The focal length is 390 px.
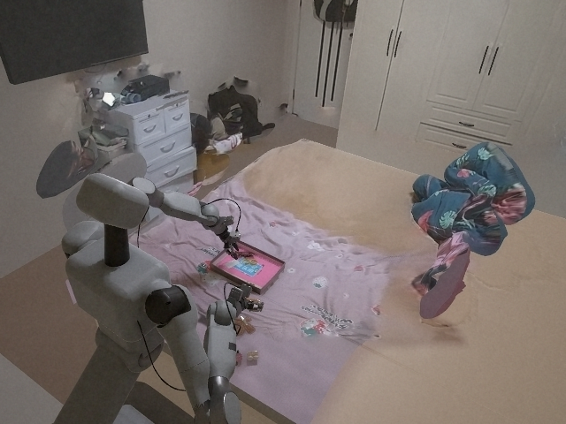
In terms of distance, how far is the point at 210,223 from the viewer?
1796 millimetres

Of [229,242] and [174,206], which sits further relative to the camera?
[229,242]

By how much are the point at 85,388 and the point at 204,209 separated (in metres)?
0.828

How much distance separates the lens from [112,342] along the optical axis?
4.337 feet

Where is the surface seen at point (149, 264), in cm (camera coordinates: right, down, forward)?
(-40.4, 16.0, 118.4)

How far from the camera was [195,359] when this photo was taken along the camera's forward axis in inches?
42.72

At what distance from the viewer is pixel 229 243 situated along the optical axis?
75.62 inches

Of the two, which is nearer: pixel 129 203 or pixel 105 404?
pixel 129 203

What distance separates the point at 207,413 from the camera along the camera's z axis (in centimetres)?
105.6

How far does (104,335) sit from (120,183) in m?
0.605

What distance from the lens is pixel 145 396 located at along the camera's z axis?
178.3cm

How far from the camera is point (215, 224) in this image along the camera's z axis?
183.8 centimetres

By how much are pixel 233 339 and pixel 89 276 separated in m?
0.481

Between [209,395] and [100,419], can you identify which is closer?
[209,395]

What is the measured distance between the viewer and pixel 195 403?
1.058 meters

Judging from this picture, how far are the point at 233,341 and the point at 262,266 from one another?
0.796 m

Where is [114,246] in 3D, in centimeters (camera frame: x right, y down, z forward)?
(-49.3, 10.2, 113.9)
